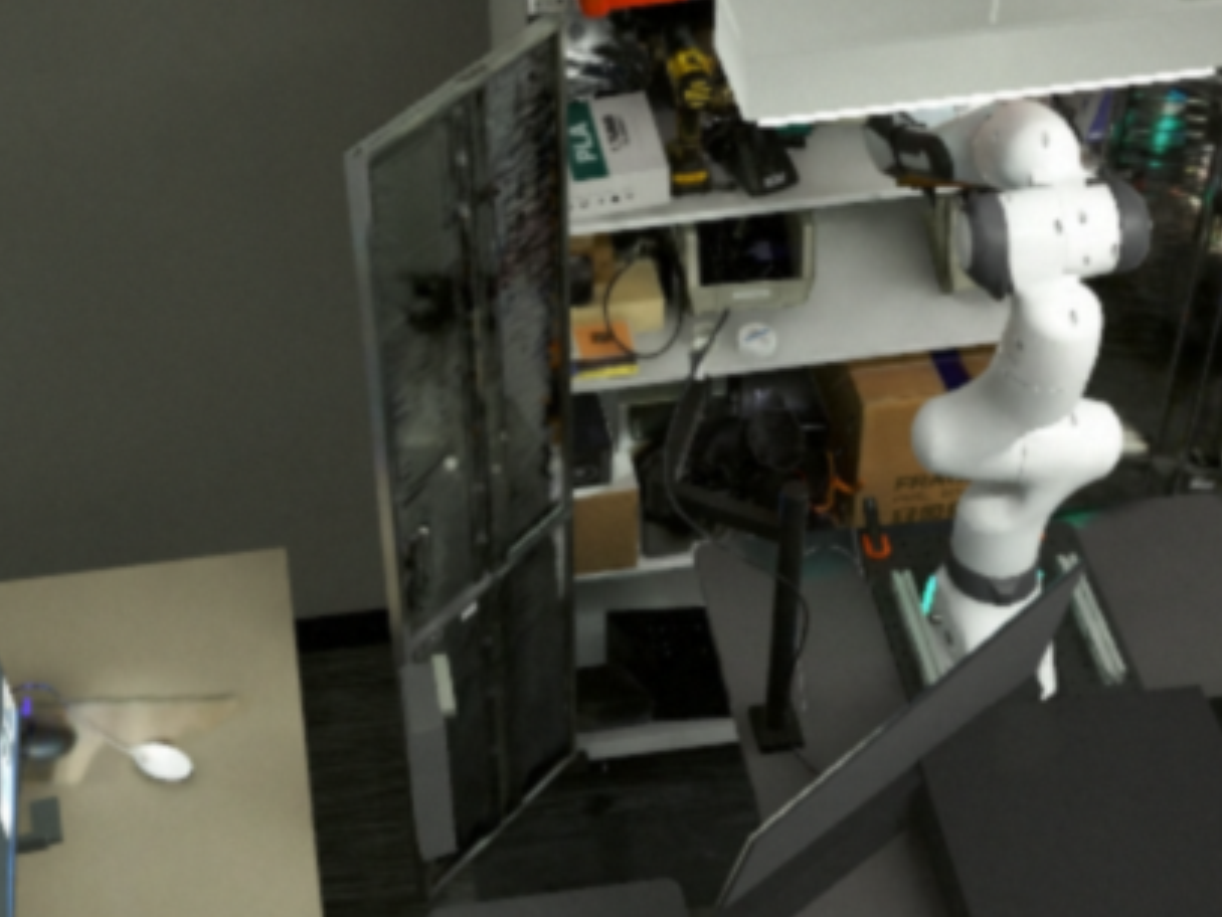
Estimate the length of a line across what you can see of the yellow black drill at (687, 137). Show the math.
Actual size ≈ 24.6 cm
Endpoints: (687, 33), (687, 195)
Size in the image = 195 - 33 = 162 px
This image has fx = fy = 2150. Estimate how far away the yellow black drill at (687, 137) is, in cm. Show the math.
Depth = focal length * actual size / size in the image = 2150 * 24.6 / 162 = 326.5 cm
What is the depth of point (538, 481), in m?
3.47
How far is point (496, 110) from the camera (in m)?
2.94
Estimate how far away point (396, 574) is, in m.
3.23
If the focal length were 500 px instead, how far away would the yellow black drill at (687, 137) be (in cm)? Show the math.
Depth = focal length * actual size / size in the image = 500 * 24.6 / 162 = 75.9 cm
